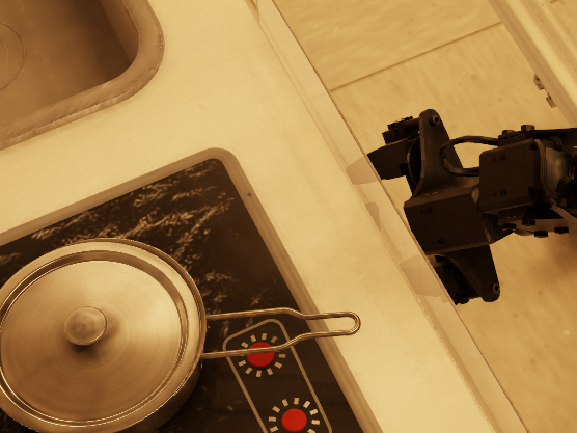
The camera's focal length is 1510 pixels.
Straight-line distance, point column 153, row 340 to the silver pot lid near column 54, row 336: 44 mm.
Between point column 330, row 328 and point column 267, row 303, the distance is 32 mm.
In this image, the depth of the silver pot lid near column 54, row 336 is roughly 668 mm.
